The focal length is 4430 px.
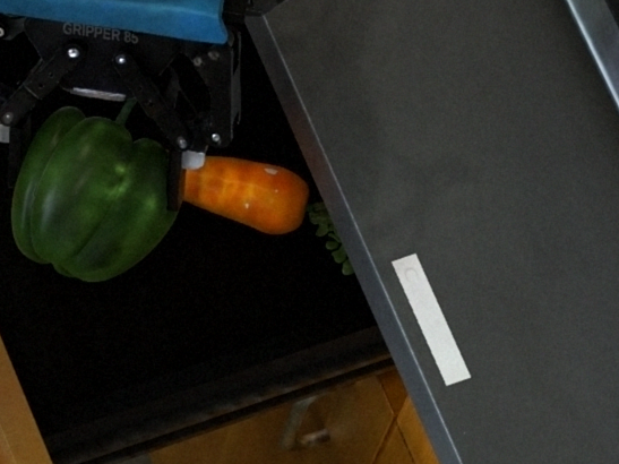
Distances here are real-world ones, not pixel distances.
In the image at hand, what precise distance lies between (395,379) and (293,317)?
0.077 m

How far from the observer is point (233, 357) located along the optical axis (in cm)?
241.3

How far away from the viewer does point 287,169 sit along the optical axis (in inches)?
99.38

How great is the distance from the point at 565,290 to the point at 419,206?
0.091 metres

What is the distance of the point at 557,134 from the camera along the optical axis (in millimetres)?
2422

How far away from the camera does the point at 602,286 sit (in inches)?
94.08

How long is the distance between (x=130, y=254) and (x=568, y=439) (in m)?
0.253

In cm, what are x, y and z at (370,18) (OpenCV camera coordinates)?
(3.4, -11.7, 243.3)

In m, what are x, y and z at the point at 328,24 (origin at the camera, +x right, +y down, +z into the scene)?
(0.011, -0.114, 2.427)

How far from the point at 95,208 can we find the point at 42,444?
13.0 centimetres

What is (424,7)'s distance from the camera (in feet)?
8.005

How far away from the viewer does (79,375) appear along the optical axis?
8.062 feet

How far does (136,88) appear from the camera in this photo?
91.32 inches

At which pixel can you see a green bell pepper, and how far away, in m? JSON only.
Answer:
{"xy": [82, 218], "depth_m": 2.332}

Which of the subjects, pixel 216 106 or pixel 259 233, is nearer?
pixel 216 106

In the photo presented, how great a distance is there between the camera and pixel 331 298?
249.7 centimetres

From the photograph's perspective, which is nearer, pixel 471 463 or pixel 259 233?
pixel 471 463
